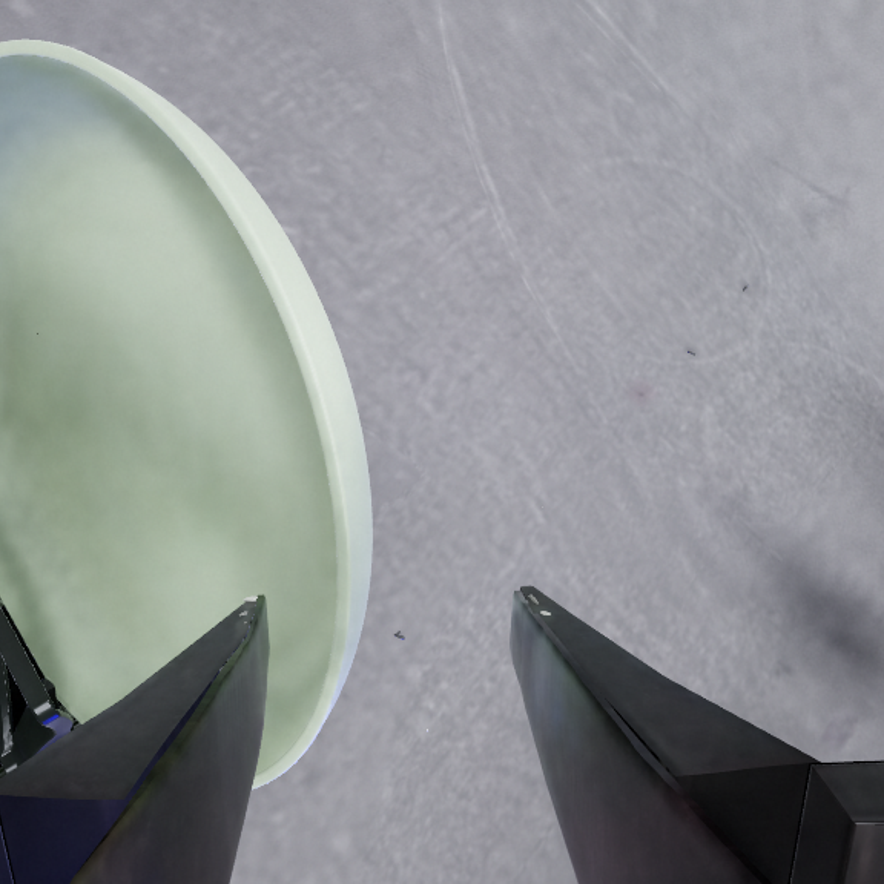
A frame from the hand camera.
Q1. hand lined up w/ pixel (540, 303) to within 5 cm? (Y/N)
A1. N

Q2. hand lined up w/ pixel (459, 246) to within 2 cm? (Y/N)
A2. N

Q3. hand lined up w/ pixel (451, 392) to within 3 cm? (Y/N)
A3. N

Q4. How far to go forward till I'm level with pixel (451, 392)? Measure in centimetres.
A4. About 22.0 cm.

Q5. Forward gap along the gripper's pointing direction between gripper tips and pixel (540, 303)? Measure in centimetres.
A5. About 25.6 cm, forward only.

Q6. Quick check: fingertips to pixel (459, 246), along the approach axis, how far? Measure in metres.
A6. 0.269 m along the approach axis.

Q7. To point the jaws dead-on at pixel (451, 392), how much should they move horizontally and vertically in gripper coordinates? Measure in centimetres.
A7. The gripper should go 3.4 cm right and 2.5 cm down.

